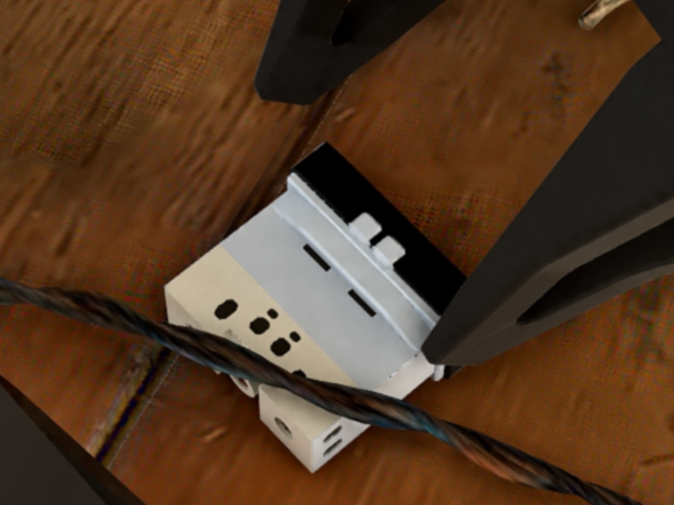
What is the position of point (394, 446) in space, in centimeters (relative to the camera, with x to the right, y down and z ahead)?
(1.0, 3.3, 40.1)

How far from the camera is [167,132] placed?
43.0 centimetres

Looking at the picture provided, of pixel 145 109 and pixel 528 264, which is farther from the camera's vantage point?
pixel 145 109

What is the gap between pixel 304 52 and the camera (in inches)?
15.92

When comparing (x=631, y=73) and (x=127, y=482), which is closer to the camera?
(x=631, y=73)

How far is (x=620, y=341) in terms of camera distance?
1.370 feet

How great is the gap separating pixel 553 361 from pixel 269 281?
54 mm

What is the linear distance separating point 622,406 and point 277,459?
0.061 meters

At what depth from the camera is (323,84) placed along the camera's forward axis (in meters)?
0.417

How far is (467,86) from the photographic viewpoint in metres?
0.444

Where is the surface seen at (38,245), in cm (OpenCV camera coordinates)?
(-5.2, -0.1, 41.3)

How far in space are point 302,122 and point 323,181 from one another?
0.041m

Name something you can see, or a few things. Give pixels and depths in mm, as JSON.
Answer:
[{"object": "dark twisted cable", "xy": [236, 359], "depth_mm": 380}, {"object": "beige wire offcut", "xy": [593, 13], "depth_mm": 452}]

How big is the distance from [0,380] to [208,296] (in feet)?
0.684

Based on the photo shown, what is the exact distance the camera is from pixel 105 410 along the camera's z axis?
398 millimetres

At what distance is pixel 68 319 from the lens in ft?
1.333

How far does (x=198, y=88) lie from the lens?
17.16 inches
